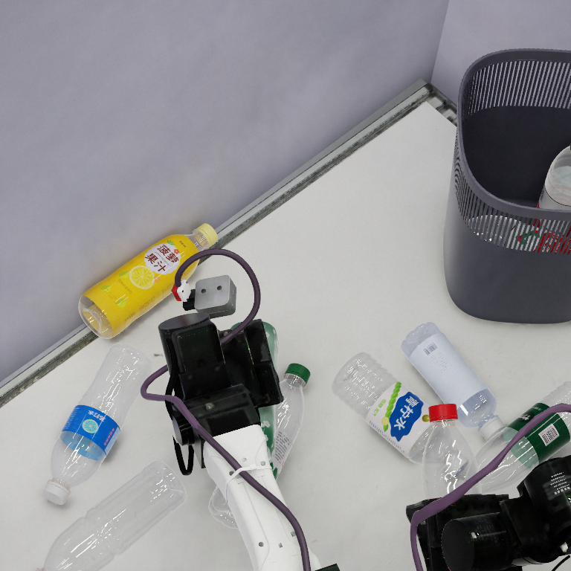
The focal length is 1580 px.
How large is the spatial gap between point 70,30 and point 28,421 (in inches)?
23.43

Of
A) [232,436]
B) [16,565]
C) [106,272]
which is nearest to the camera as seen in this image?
[232,436]

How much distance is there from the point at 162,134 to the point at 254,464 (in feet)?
1.628

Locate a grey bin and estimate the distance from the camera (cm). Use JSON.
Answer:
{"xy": [487, 152], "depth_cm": 213.9}

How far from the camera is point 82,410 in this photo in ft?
6.415

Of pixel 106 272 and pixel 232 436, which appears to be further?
pixel 106 272

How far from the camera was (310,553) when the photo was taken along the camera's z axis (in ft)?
5.039

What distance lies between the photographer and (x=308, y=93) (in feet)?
6.940

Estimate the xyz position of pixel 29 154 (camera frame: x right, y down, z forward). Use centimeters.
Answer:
(-27.9, -14.3, 172.6)

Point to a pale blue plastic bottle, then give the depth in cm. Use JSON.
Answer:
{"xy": [430, 358], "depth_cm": 203.0}

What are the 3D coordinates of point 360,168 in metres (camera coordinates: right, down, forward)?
(0.106, -0.166, 2.247)

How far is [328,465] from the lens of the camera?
200.1cm

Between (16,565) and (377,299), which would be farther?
(377,299)

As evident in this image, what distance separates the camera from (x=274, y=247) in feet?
7.115

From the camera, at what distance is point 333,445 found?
201.5 cm

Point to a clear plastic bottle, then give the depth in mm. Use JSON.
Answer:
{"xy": [106, 401], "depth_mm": 1963}

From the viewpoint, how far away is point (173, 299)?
211.6 centimetres

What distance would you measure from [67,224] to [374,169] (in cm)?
53.2

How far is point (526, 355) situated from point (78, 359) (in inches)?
23.25

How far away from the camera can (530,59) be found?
199.7 cm

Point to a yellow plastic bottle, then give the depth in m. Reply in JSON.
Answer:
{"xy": [143, 288], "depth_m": 2.051}
